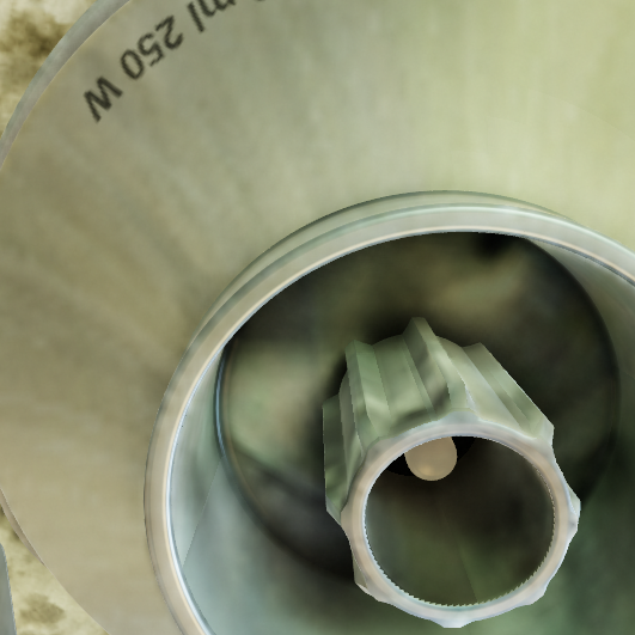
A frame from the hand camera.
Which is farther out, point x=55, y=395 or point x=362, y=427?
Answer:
Point x=55, y=395.
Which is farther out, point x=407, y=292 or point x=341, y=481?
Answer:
Point x=407, y=292.
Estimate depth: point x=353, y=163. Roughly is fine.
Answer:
Around 8 centimeters.
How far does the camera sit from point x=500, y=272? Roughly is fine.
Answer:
Around 9 centimeters.
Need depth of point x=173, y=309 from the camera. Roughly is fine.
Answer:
Around 8 centimeters.
